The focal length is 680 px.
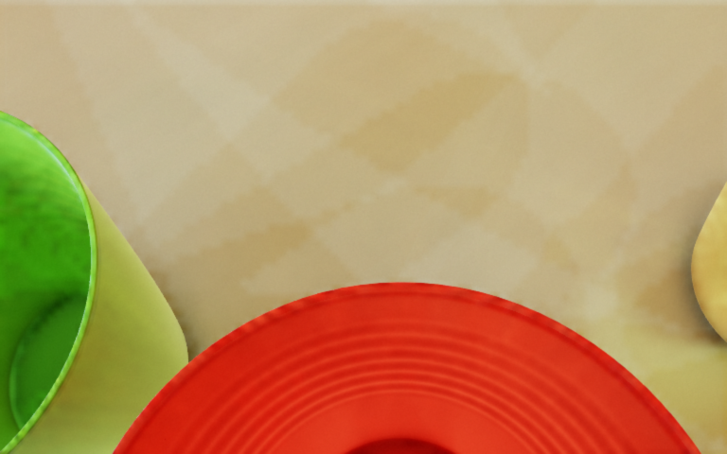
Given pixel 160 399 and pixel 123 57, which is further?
pixel 123 57

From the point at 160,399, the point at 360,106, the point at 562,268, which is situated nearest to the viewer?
the point at 160,399

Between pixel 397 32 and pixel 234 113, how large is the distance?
0.06 meters

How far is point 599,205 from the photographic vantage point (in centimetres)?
20.4

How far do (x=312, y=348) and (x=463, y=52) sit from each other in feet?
0.51

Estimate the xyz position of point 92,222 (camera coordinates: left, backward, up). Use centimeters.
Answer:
(4.7, -11.7, 0.1)

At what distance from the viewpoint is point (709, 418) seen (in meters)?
0.18

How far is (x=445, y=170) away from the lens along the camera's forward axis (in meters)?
0.21

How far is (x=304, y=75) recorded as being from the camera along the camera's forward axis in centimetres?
22.9

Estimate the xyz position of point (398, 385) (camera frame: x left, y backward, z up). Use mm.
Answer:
(-6, -124, -29)

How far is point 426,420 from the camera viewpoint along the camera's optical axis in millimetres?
143

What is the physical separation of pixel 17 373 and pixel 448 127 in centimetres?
14.8

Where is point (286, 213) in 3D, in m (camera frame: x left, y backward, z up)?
(0.024, -0.211, 0.004)

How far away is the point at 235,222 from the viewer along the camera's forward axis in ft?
0.69

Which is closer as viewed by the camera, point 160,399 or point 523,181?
point 160,399

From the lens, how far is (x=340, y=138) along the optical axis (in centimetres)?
21.9

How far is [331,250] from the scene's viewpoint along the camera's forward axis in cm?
20.5

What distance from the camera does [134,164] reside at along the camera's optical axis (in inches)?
8.71

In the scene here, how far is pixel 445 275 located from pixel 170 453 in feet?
0.40

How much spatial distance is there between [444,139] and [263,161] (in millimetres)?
58

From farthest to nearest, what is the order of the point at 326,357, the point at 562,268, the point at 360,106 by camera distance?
1. the point at 360,106
2. the point at 562,268
3. the point at 326,357

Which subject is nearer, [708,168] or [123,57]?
[708,168]

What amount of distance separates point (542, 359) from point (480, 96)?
0.469ft
